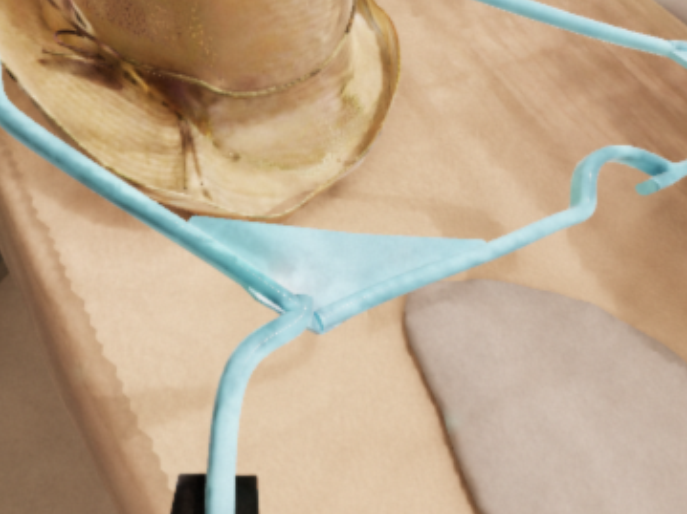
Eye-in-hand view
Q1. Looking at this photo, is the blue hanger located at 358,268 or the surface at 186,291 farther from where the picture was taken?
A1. The surface at 186,291.

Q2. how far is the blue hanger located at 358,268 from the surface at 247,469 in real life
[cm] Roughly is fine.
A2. 14 centimeters.

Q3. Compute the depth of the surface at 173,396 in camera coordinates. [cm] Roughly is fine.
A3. 22 centimeters.

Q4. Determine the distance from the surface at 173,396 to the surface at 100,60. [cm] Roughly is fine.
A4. 18 centimeters.

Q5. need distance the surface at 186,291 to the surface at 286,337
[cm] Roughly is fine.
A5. 15 centimeters.

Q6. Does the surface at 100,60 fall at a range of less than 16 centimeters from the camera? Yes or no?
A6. No.

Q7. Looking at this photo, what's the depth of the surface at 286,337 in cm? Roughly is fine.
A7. 11 centimeters.

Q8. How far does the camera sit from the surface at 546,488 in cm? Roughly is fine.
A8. 26 centimeters.

